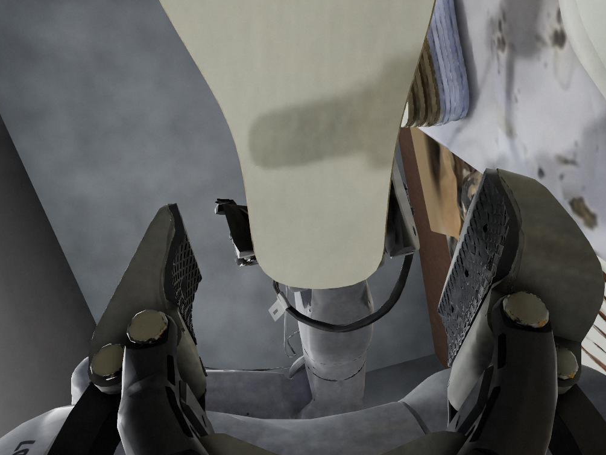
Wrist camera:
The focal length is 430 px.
Query: From the surface at (344, 316), how far is the surface at (480, 354), in inches?
Result: 13.4 in
Query: What is the distance between the camera and the surface at (480, 354), in inches?
Result: That's 3.5 in.
Query: Distance to the surface at (511, 106) exceeds distance to the surface at (219, 95) by how much, in inches?
Result: My estimate is 6.5 in.
Query: Between the surface at (553, 331) and the surface at (345, 253), which is at greater depth?
Result: It's the surface at (345, 253).
Query: Can you measure the surface at (511, 106) to the surface at (345, 253), in inches?
Result: The distance is about 7.7 in.
Query: How far away from the viewer does the surface at (344, 316) sit, in inches?
Result: It's about 16.7 in away.
